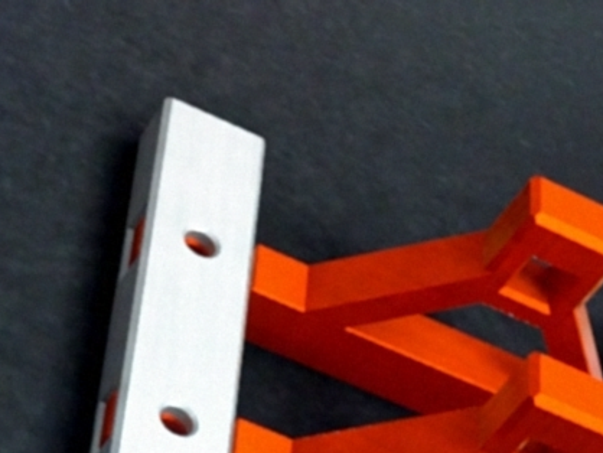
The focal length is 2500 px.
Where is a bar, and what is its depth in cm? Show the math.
Position in the image: (189, 159)
Edge pixels: (105, 356), (237, 377)
Size in pixels = sqrt((237 - 105)**2 + (377 - 356)**2) = 134 px
True size ~ 2.0 cm
Distance from the camera = focal length * true size / size in pixels = 2500 * 2.0 / 134 = 37.3 cm
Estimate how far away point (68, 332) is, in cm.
37.5
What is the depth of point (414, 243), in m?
0.431
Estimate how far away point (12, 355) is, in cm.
36.6
